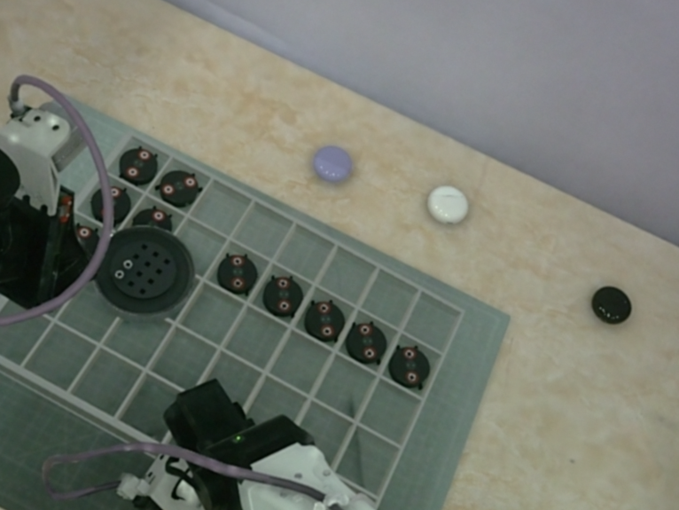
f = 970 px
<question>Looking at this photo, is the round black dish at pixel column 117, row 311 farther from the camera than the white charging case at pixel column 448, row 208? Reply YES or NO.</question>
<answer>NO</answer>
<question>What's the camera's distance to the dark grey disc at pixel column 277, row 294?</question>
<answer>1079 millimetres</answer>
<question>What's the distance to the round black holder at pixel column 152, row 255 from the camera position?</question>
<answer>1048 millimetres</answer>
